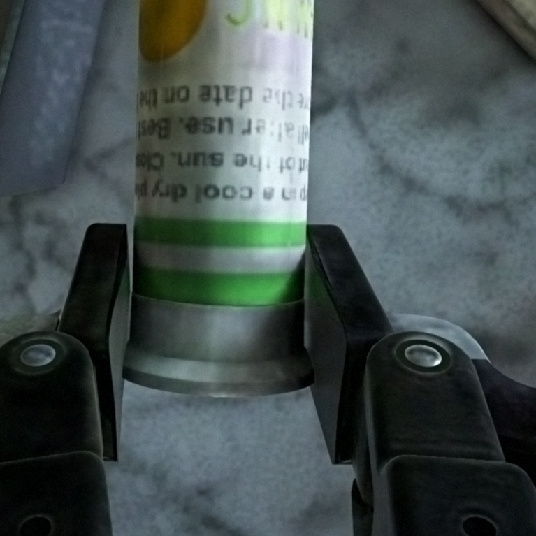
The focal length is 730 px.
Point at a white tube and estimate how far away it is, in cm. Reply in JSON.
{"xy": [194, 170], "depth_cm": 10.8}
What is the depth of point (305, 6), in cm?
11.2
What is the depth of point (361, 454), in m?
0.093
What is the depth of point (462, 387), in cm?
8.0
